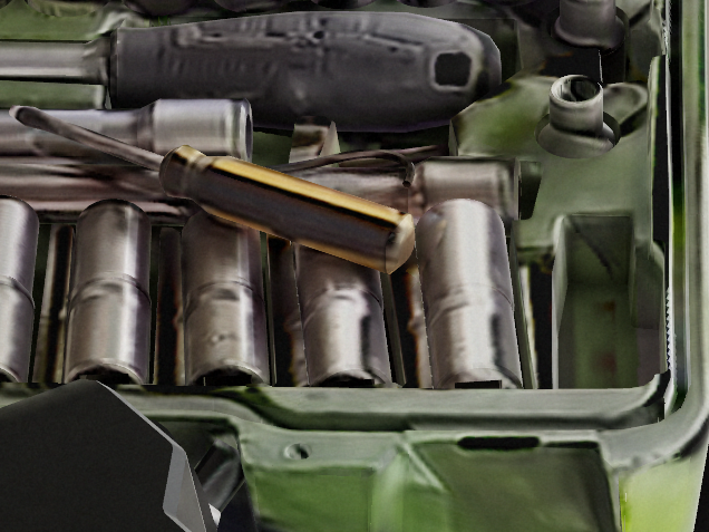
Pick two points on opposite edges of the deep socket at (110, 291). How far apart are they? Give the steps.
Physical span ≈ 2.1 cm
Edge pixels: (72, 290), (149, 293)
Span in the image = sqrt((149 - 72)^2 + (293 - 290)^2) = 77 px
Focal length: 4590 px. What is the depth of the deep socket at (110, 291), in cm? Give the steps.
Distance from the camera = focal length * physical span / span in the image = 4590 * 2.1 / 77 = 125.2 cm
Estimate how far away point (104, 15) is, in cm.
136.1
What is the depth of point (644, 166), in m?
1.30
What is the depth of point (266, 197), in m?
1.26
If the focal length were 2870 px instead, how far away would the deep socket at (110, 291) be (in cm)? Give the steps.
Distance from the camera = focal length * physical span / span in the image = 2870 * 2.1 / 77 = 78.3 cm
